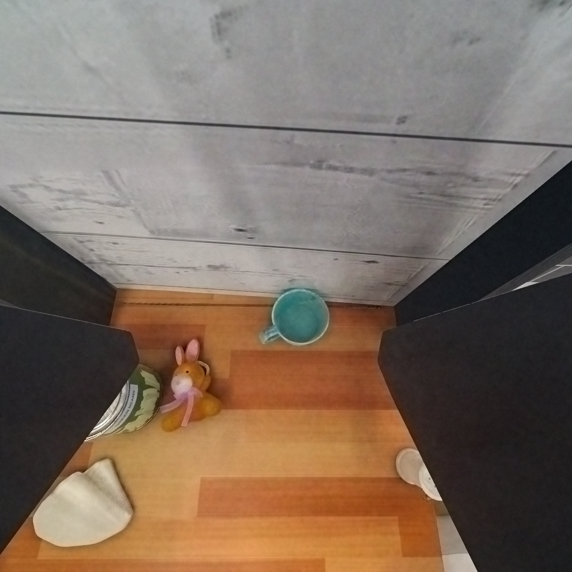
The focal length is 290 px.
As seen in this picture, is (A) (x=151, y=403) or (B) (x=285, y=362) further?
(B) (x=285, y=362)

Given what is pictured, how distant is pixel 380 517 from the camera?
263 millimetres

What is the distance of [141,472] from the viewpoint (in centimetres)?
27.1

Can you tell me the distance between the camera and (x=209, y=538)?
0.254 m

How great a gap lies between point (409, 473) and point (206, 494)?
7.31 inches

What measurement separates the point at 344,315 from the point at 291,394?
0.106 meters

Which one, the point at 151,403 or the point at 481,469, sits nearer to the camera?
the point at 481,469

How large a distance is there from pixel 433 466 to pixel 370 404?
263mm

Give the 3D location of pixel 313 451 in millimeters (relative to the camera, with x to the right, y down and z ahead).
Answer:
(27, 163, 281)

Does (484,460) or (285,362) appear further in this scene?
(285,362)

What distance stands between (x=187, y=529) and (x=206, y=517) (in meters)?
0.019

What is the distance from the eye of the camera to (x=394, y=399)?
0.075m

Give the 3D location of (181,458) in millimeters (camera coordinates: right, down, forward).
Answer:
(-101, 167, 276)

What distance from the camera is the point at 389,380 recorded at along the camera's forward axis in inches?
3.09

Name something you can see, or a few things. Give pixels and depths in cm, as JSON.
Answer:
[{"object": "white folded cloth", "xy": [81, 506], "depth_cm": 25.5}, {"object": "orange toy", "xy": [197, 401], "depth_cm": 27.2}, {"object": "teal mug", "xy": [303, 313], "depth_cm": 33.0}, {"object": "can", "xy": [145, 403], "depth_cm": 25.9}]

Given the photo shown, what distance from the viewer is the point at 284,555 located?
0.823ft

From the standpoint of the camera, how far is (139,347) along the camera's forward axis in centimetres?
31.5

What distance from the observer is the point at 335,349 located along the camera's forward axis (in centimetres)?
31.9
